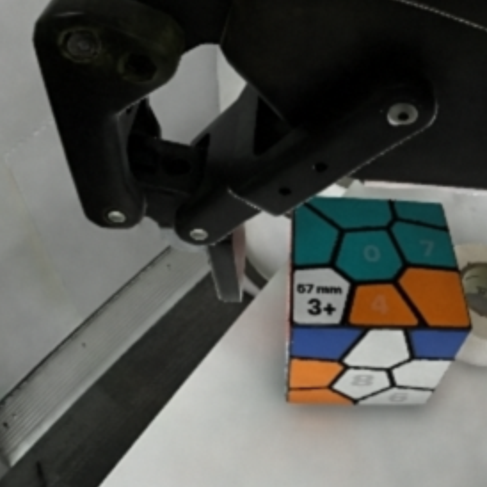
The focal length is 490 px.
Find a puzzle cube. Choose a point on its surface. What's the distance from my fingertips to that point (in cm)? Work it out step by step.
Where the fingertips would meet: at (369, 298), depth ≈ 17.0 cm
Puzzle cube: at (370, 335), depth ≈ 14.7 cm
Ahead = object depth - fingertip depth = 14.7 - 17.0 = -2.3 cm
Right of the fingertips ≈ -0.3 cm
Down from the fingertips ≈ 1.1 cm
Total distance = √(ahead² + right² + down²) = √((-2.3)² + (-0.3)² + 1.1²) = 2.6 cm
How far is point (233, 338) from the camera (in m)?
0.208
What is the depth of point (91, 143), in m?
0.083
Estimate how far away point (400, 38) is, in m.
0.065
